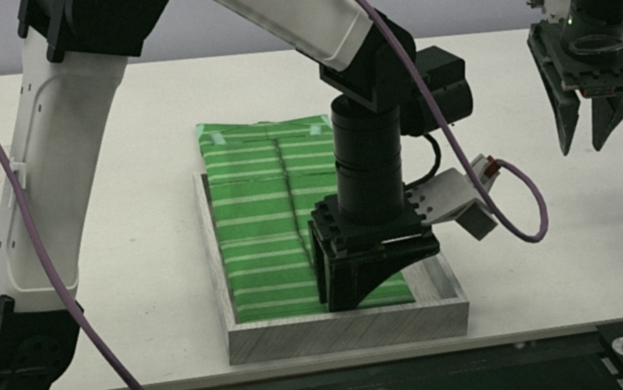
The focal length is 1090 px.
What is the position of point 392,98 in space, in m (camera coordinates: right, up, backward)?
(0.065, 0.077, -0.874)

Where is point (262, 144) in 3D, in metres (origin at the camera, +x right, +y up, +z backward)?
(-0.056, 0.058, -1.244)

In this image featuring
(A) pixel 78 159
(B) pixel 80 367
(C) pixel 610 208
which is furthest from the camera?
(C) pixel 610 208

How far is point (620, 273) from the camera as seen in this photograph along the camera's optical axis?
1107 mm

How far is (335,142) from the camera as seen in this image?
0.922 m

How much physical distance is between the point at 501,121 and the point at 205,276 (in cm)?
49.3

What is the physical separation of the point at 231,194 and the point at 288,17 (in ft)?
1.312

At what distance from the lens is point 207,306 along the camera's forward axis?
106.0cm

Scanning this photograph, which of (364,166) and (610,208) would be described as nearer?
(364,166)

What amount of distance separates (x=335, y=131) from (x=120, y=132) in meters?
0.531

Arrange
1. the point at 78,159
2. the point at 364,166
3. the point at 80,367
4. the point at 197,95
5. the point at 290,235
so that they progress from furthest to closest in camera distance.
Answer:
the point at 197,95
the point at 290,235
the point at 80,367
the point at 364,166
the point at 78,159

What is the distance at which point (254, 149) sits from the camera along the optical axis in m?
1.234

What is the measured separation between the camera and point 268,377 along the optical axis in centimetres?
98.7

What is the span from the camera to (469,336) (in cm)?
102.0

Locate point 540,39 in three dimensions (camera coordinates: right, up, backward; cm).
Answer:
(22.6, 15.3, -108.1)

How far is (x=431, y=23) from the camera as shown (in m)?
1.665

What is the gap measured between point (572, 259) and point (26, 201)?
60.5cm

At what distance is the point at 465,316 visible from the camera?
1.008m

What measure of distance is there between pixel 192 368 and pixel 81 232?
246 mm

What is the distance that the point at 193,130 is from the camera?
1382 mm

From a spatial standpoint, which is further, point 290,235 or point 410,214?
point 290,235

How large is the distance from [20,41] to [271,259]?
63.4 centimetres

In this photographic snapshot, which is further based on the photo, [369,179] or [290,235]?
[290,235]
